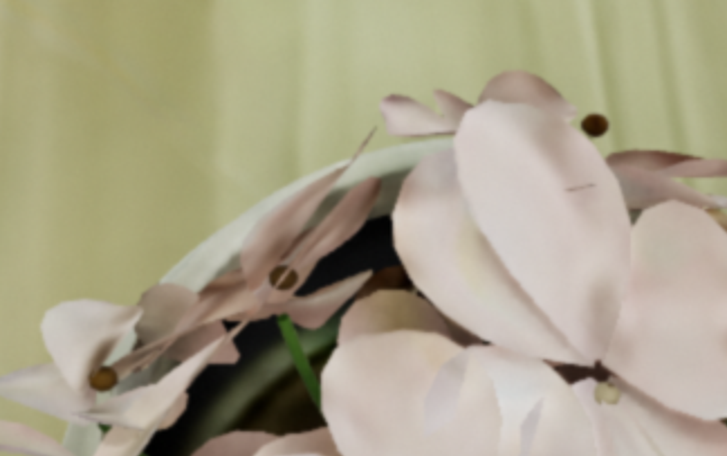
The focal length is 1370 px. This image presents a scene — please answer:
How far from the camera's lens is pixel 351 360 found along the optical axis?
0.121 m

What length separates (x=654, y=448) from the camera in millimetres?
121

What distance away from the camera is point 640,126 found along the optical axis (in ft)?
0.924

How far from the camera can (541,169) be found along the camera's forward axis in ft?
0.421

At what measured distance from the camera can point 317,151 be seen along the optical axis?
28.4cm

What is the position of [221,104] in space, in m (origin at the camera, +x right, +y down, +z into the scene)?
(-0.029, -0.025, 0.291)

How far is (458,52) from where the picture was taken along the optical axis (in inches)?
11.57

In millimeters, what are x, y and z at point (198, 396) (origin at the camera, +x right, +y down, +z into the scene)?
(-20, 20, 166)

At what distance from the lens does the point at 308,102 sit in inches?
11.42

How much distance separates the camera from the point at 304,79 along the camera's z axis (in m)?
0.293

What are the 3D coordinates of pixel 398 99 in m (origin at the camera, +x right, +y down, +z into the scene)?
(0.004, -0.013, 0.139)

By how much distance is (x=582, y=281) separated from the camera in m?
0.125
